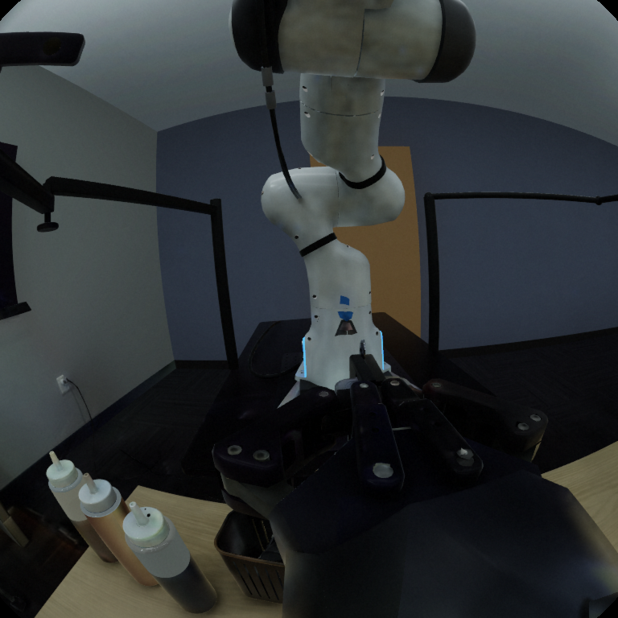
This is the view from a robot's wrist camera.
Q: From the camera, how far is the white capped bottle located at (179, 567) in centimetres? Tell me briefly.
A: Estimated at 16.2 centimeters.
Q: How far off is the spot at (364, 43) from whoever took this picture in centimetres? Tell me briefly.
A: I'd estimate 15.2 centimeters.
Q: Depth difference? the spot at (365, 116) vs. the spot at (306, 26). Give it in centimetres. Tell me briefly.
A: Something like 15.3 centimeters.
